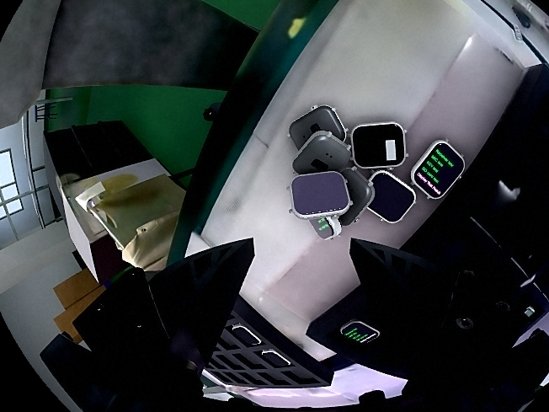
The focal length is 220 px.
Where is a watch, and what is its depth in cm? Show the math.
Position in the image: (308, 203)
Edge pixels: (290, 200), (348, 193)
Span in pixels = √((348 - 290)² + (200 - 193)²) = 58 px
Real span ≈ 4.4 cm
Depth = focal length · real span / span in pixels = 220 · 4.4 / 58 = 16.7 cm
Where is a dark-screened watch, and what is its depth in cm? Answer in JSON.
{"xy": [385, 200], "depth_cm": 17.8}
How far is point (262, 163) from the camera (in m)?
0.222
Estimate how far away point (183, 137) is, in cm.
121.9
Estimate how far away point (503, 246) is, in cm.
13.5
